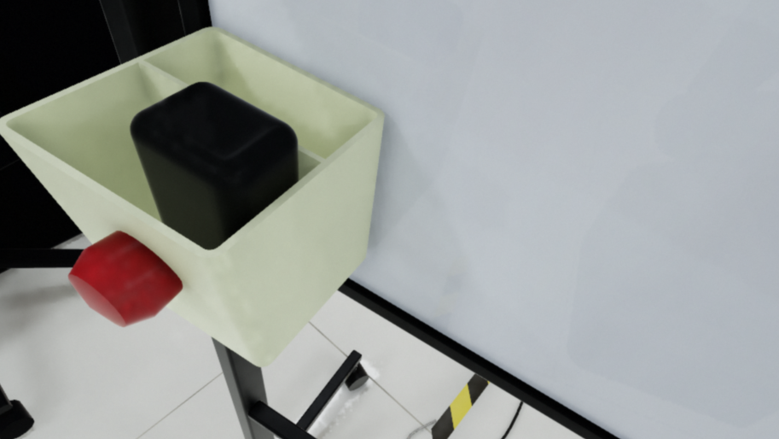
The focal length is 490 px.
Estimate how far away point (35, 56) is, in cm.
95.3
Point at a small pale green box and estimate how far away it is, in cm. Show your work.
Location: (337, 164)
Edge pixels: (70, 272), (383, 120)
Span in the image = √((383 - 70)² + (272 - 120)²) = 348 px
True span ≈ 12.8 cm
Distance = focal length · true span / span in the image = 490 · 12.8 / 348 = 18.0 cm
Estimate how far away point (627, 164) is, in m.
0.176
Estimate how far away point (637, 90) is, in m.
0.158
